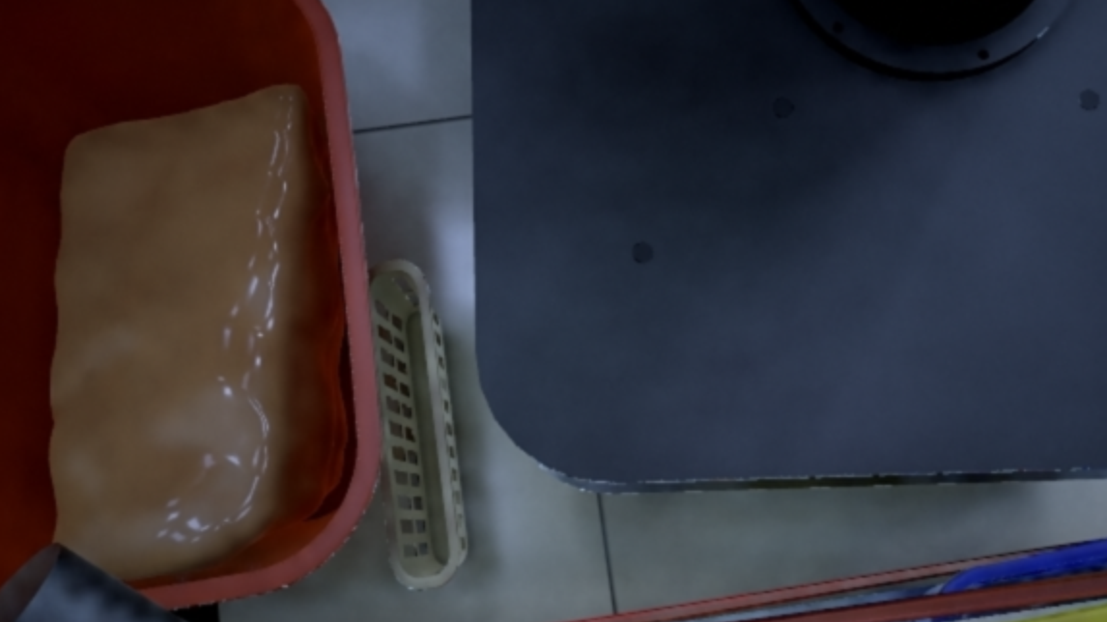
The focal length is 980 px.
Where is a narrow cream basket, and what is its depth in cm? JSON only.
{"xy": [443, 472], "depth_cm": 83.7}
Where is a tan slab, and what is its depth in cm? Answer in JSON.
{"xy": [201, 199], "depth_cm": 82.7}
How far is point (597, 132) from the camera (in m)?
0.594
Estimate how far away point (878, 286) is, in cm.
58.4
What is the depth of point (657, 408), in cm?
57.5
